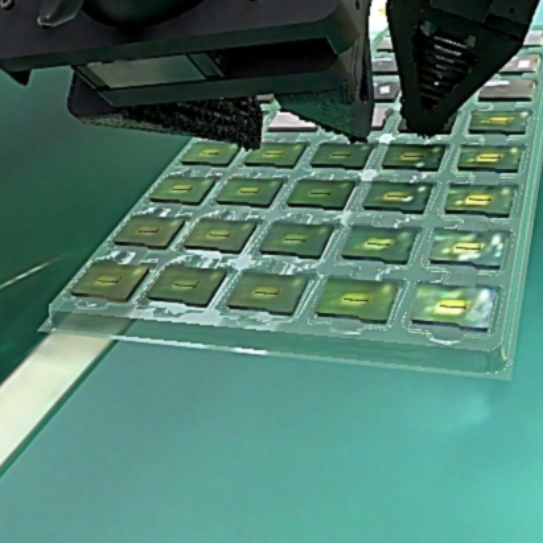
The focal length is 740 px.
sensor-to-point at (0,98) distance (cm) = 60.3
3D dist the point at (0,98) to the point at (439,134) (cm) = 36.6
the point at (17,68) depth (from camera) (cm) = 20.3
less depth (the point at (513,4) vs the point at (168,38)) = point at (168,38)
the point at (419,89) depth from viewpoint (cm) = 38.9
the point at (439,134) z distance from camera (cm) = 40.8
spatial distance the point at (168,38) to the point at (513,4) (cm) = 19.8
